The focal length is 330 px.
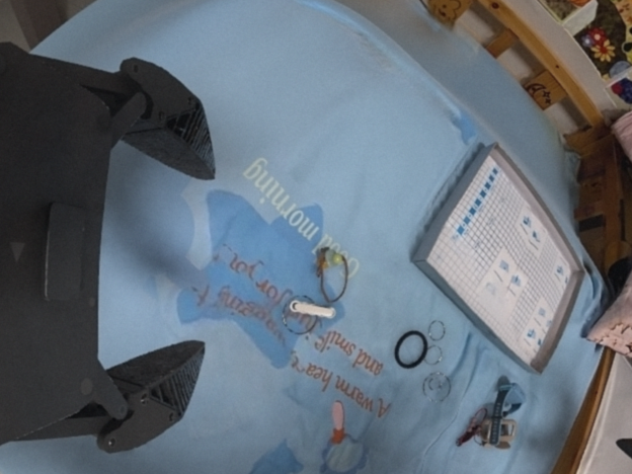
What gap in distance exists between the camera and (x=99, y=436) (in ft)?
0.263

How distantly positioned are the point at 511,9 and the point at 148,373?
46.36 inches

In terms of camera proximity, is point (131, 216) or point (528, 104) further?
point (528, 104)

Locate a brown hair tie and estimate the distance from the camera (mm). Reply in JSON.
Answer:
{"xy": [329, 256], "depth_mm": 373}

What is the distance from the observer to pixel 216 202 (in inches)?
12.91

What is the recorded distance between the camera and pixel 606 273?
62.3 cm

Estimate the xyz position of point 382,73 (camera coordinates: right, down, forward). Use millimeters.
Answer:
(86, -218, 396)

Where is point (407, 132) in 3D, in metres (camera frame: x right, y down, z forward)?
(0.121, -0.141, 0.415)

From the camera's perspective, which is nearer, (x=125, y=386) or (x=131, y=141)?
(x=125, y=386)

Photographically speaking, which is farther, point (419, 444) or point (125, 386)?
point (419, 444)

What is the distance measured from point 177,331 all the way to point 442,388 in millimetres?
382

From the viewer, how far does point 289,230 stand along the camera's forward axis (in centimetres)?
37.8

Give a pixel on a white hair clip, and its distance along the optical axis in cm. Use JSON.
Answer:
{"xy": [318, 308], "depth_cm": 37.6}

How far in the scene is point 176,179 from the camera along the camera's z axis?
0.316 metres

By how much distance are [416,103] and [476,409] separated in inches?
19.00

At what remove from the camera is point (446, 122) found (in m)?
0.451

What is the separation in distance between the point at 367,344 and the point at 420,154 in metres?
0.265

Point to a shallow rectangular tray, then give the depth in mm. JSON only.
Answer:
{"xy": [516, 296], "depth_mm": 493}

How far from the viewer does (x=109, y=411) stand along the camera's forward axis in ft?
0.283

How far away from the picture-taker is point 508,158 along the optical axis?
18.40 inches
